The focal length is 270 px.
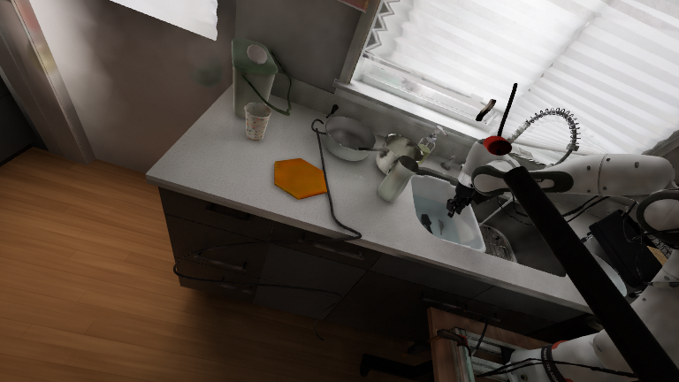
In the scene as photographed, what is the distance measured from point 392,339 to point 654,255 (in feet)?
4.022

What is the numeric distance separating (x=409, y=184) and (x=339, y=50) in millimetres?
607

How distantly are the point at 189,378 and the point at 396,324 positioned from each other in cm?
97.8

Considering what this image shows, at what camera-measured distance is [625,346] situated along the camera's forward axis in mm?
290

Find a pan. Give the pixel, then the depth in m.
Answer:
(337, 128), 1.184 m

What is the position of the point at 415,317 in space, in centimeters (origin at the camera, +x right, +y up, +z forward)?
(36.1, -59.4, 125.3)

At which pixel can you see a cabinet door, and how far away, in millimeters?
[397,307], 1200 millimeters

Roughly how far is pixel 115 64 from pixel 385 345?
2.019 m

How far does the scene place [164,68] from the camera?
1244 millimetres

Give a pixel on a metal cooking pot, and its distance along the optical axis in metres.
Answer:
(397, 144), 1.151 metres

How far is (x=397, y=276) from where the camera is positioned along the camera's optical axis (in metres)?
1.008

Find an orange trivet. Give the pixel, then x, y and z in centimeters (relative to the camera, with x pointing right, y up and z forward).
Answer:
[295, 173], at (-15.1, 5.9, 91.6)

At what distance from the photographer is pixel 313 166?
3.183ft

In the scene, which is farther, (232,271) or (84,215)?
(84,215)

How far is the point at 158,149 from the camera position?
1607mm

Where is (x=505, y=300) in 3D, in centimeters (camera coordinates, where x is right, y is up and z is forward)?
(65.3, -43.0, 104.7)

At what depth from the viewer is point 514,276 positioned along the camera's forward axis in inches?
37.26

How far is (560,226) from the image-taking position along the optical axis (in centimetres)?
35.9

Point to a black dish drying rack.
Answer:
[637,286]

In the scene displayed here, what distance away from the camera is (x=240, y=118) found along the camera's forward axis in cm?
102.4

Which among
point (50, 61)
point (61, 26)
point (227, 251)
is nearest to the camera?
point (227, 251)

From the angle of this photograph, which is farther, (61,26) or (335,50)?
(61,26)

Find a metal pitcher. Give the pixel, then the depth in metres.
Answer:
[391,186], 0.941 metres
